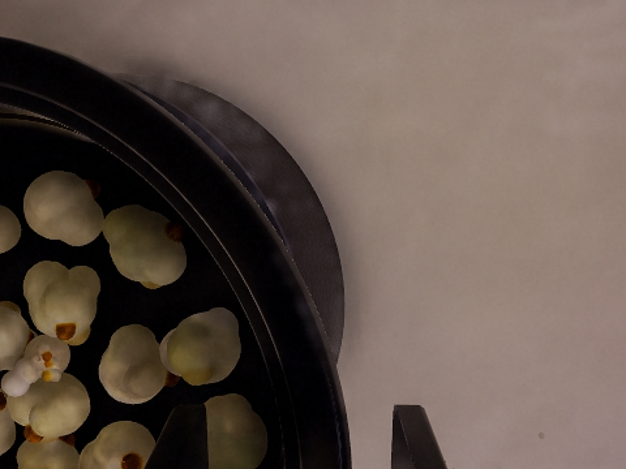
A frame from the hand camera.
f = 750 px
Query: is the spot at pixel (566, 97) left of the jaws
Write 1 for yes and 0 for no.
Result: 0
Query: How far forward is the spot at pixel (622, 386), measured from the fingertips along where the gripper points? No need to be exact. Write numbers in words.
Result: Seven centimetres.
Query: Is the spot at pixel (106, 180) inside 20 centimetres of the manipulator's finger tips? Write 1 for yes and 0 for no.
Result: 1
